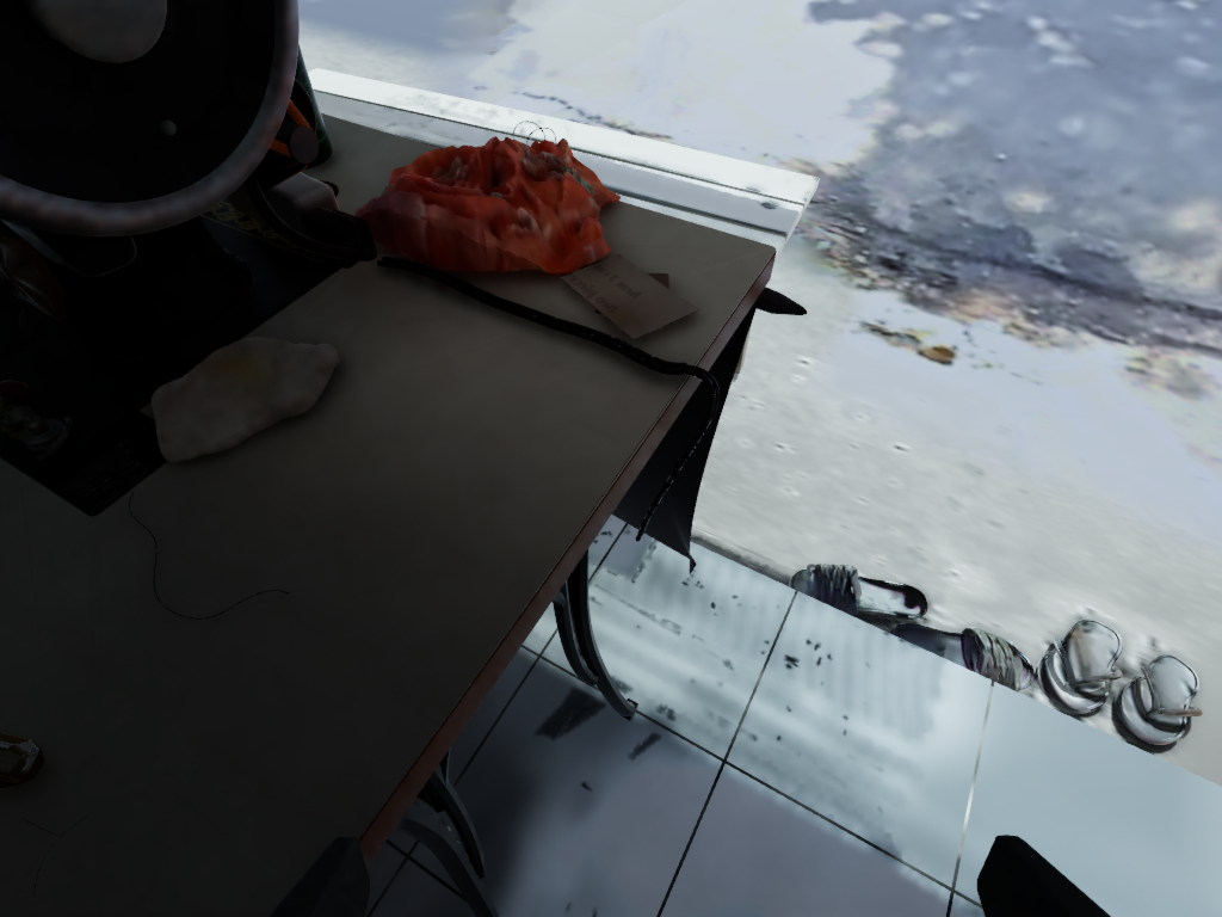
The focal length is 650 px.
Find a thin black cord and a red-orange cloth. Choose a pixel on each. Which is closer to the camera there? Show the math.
Thin black cord: pixel (491, 302), depth: about 31.1 cm
Red-orange cloth: pixel (542, 182), depth: about 35.2 cm
Comparison: 31.1 < 35.2
Closer to the camera: thin black cord
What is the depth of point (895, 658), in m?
0.974
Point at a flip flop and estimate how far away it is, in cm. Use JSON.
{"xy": [1075, 660], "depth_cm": 107.1}
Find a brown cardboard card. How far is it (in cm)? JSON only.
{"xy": [622, 284], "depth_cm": 32.1}
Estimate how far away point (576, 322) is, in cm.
30.8
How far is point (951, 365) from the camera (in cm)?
154.0
